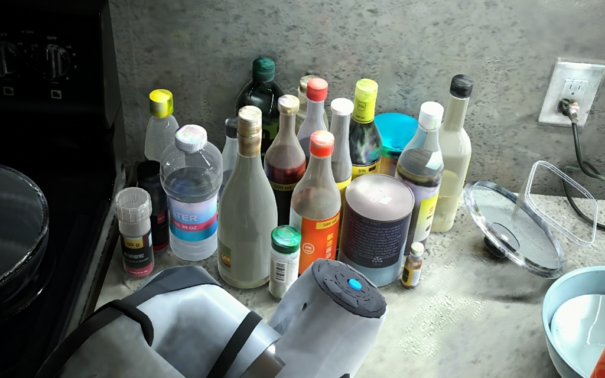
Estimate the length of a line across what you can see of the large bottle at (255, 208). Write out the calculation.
Physical span: about 8.0 cm
Endpoints: (218, 208), (277, 208)
Span in the image = 277 - 218 = 59 px
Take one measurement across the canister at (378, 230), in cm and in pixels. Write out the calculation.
Physical span: about 9.3 cm
Endpoints: (342, 222), (406, 236)
Span in the image = sqrt((406 - 342)^2 + (236 - 222)^2) = 66 px
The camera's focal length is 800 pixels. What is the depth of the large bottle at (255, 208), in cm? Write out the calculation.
Distance from the camera = focal length * physical span / span in the image = 800 * 8.0 / 59 = 108.5 cm
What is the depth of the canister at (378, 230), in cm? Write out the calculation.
Distance from the camera = focal length * physical span / span in the image = 800 * 9.3 / 66 = 112.7 cm
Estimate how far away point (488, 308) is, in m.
1.158
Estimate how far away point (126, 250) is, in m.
1.124
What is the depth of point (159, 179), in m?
1.118
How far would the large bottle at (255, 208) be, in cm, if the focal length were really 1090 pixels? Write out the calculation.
Distance from the camera = focal length * physical span / span in the image = 1090 * 8.0 / 59 = 147.8 cm
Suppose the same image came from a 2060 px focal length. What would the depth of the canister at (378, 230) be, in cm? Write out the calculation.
Distance from the camera = focal length * physical span / span in the image = 2060 * 9.3 / 66 = 290.3 cm
